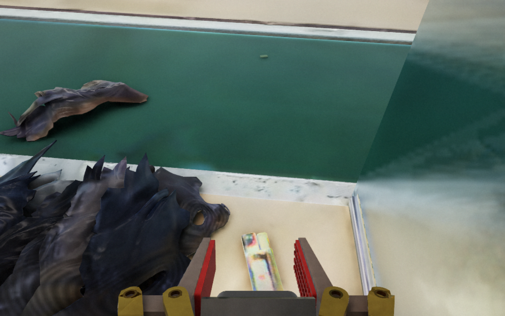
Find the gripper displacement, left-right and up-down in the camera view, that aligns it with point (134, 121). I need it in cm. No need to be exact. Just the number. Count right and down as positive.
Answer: (-17, -7)
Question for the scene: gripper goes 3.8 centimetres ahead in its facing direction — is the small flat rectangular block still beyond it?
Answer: Yes
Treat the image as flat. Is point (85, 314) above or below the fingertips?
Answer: Below
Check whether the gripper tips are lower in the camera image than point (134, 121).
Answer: Yes
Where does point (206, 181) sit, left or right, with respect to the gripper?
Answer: left
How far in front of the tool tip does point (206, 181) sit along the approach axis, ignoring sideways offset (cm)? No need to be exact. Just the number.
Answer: 15
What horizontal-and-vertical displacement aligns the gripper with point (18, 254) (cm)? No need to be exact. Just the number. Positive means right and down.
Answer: (-18, 2)
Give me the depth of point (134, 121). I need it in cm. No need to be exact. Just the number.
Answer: 42
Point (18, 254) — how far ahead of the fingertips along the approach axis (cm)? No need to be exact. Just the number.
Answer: 3
